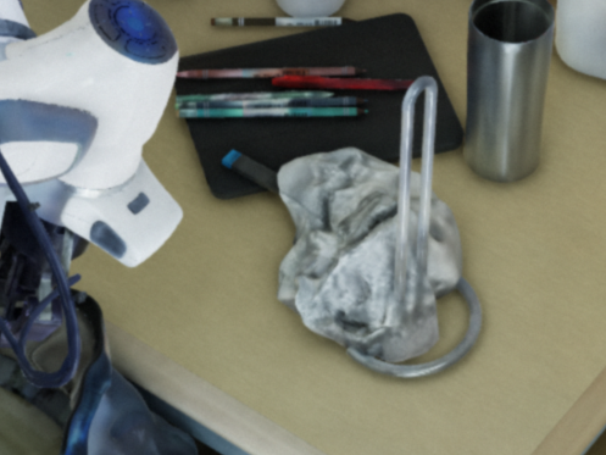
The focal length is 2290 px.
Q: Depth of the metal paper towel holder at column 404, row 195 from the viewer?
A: 1.93 metres
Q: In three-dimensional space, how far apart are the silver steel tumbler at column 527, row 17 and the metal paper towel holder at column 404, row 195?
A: 0.28 metres
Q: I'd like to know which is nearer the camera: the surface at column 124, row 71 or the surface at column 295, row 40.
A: the surface at column 124, row 71
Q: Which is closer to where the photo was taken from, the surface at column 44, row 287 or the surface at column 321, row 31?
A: the surface at column 44, row 287
